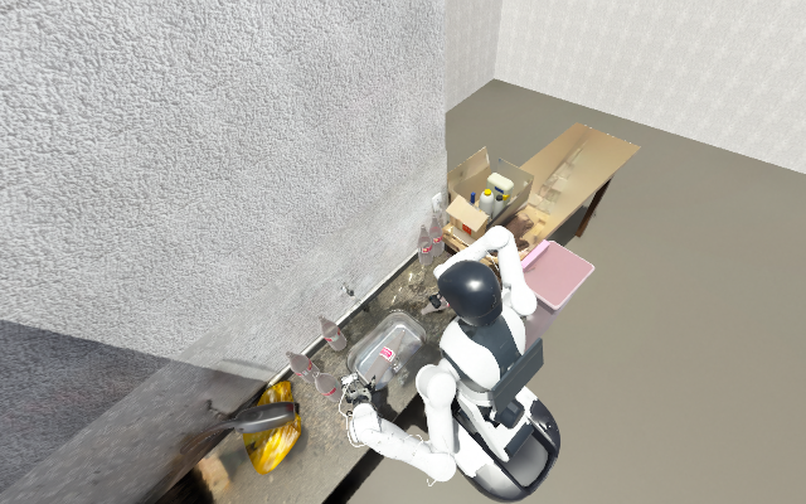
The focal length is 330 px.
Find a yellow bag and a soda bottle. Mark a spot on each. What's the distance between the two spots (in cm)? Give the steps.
Yellow bag: pixel (277, 440), depth ≈ 145.0 cm
Soda bottle: pixel (427, 252), depth ≈ 184.2 cm
Offset in the image plane ≈ 108.9 cm
Depth offset = 184.2 - 145.0 = 39.2 cm
Straight-line distance = sqrt(offset in the image plane^2 + depth offset^2) = sqrt(108.9^2 + 39.2^2) = 115.7 cm
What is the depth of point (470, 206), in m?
1.771
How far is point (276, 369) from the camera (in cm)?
156.5
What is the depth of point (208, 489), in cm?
139.1
